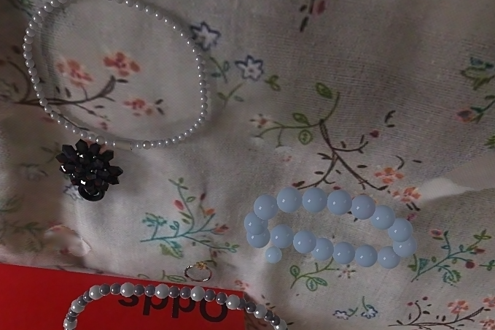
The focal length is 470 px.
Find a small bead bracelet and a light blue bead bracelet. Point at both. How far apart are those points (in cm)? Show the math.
Small bead bracelet: pixel (52, 3), depth ≈ 14.4 cm
Light blue bead bracelet: pixel (363, 206), depth ≈ 20.2 cm
Offset in the image plane ≈ 12.2 cm
Depth offset = 20.2 − 14.4 = 5.8 cm
Straight-line distance = √(offset in the image plane² + depth offset²) = √(12.2² + 5.8²) = 13.5 cm
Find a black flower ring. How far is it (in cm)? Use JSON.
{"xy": [82, 162], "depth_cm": 18.6}
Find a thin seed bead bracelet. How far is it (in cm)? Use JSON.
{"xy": [89, 296], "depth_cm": 10.1}
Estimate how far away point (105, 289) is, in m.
0.099
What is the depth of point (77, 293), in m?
0.235
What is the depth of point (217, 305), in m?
0.254
